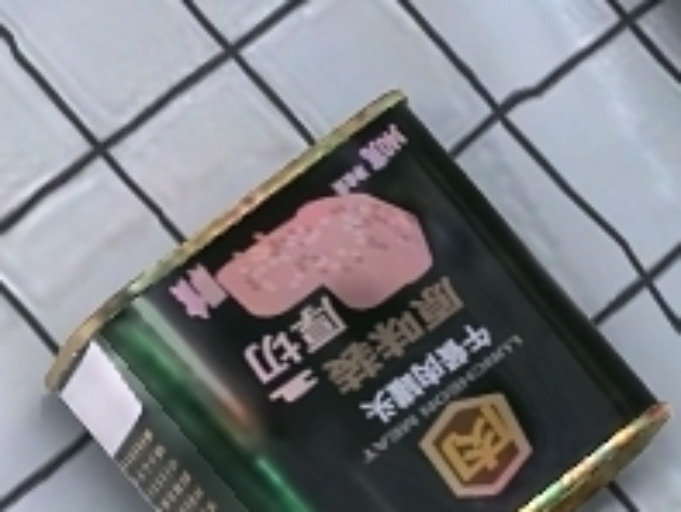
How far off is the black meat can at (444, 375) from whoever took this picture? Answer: 1.46 m
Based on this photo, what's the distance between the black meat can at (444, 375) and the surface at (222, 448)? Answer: 0.05 m
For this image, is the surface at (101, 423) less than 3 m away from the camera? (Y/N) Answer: Y
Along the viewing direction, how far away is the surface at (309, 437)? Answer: 1.44 m
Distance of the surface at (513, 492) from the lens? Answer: 1.45 m
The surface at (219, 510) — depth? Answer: 1.44 m
